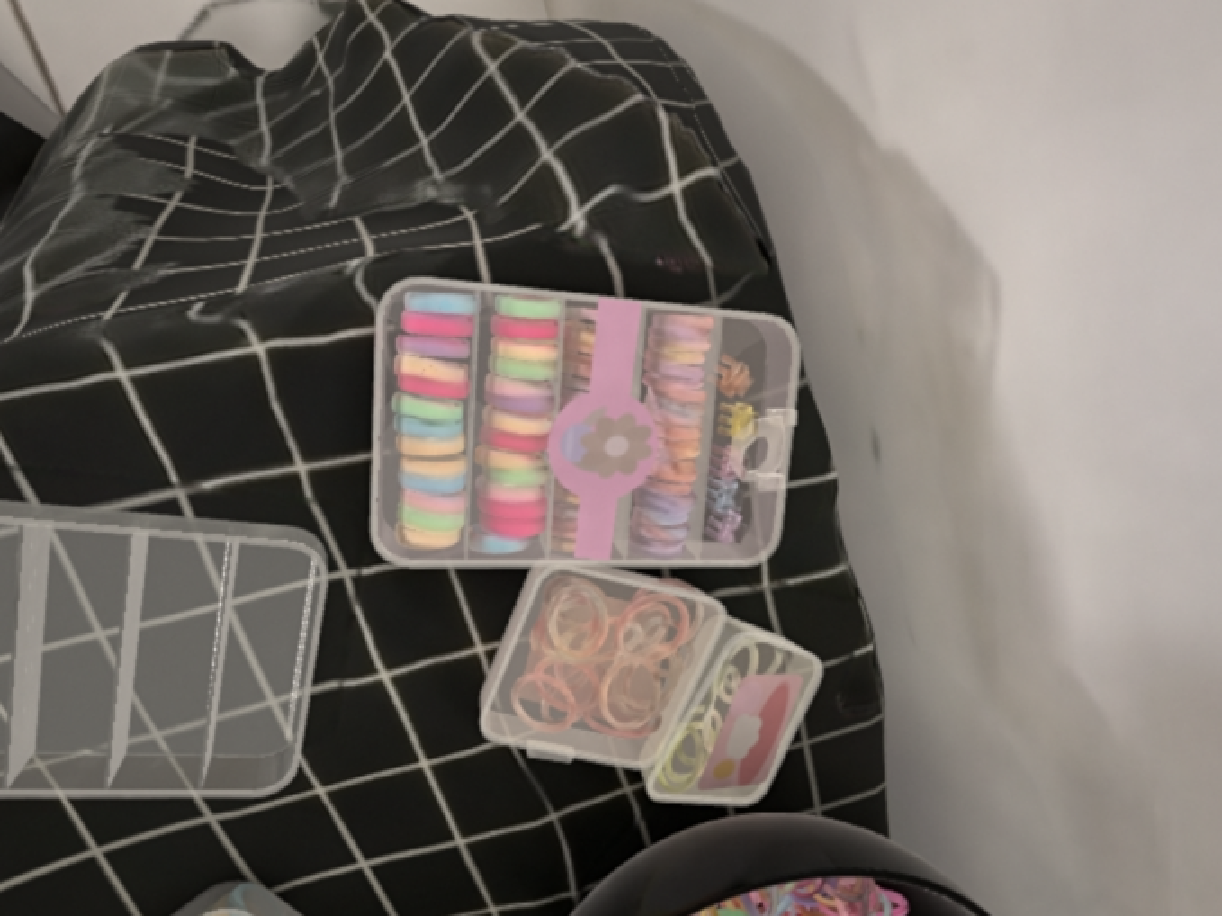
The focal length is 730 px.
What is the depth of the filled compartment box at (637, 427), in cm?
21.2
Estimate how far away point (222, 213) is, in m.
0.273
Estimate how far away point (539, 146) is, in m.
0.254
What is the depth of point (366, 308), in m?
0.201
